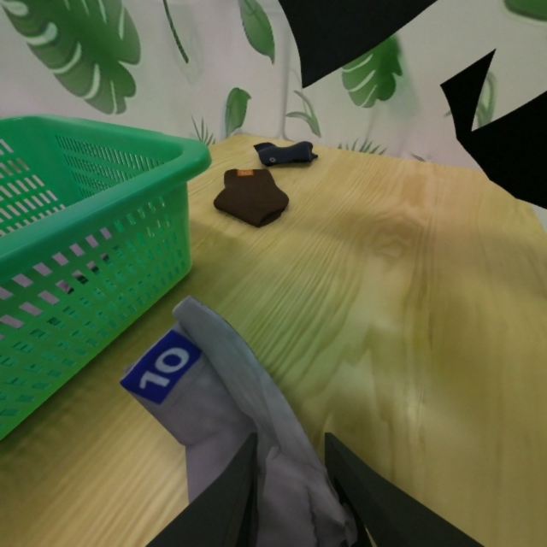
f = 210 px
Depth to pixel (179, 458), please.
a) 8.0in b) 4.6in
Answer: b
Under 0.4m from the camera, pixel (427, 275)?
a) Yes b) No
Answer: a
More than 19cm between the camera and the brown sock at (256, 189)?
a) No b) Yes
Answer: b
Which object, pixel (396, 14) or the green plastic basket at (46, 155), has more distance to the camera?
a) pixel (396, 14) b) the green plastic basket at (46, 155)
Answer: b
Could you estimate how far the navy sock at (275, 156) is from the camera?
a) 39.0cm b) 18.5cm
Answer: a
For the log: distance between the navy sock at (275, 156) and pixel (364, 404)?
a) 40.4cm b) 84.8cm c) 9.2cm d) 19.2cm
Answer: a
